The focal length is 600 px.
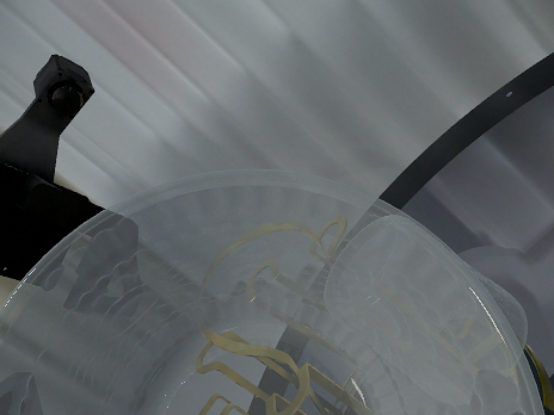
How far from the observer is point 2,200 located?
1.188ft

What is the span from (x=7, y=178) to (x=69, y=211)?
41 millimetres

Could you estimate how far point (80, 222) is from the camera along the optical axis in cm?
37.4

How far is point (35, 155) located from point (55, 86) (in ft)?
0.151

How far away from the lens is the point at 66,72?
13.97 inches

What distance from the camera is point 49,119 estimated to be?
1.207 ft

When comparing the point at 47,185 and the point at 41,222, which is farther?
the point at 41,222

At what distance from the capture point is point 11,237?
14.64 inches

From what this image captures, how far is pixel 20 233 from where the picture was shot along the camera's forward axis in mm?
375

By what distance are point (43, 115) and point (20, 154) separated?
2.8cm

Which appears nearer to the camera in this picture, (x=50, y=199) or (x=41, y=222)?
(x=50, y=199)

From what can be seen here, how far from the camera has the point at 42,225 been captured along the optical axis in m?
0.382

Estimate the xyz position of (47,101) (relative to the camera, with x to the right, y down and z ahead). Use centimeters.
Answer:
(-13.7, -6.3, 36.0)

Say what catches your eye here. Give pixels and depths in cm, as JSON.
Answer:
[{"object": "gold cup rack", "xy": [542, 372], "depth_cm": 40.5}]

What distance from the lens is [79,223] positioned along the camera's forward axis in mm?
374

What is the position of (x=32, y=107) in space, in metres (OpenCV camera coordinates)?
(-0.145, -0.059, 0.359)
